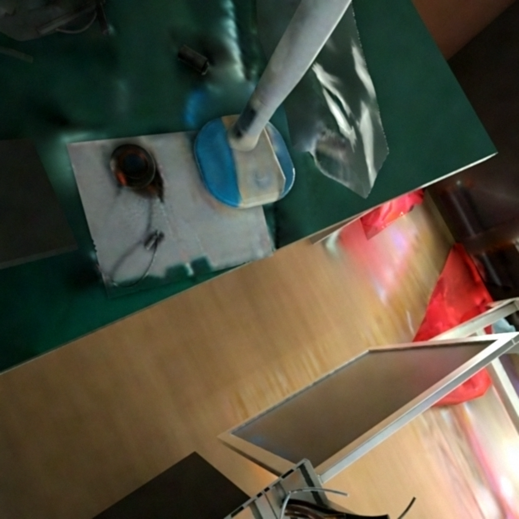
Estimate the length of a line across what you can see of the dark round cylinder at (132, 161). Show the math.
Real size ≈ 6.1 cm
Edge pixels: (132, 143), (132, 188)
Apparent size = 188 − 143 = 45 px
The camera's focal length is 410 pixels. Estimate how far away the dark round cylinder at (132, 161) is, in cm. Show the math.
Distance from the camera = focal length × real size / apparent size = 410 × 6.1 / 45 = 55.6 cm
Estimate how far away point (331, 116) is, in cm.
62.1
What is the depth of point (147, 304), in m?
0.534
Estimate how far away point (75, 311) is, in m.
0.502
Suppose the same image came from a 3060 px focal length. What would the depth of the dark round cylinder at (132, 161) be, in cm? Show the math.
Distance from the camera = focal length × real size / apparent size = 3060 × 6.1 / 45 = 414.8 cm
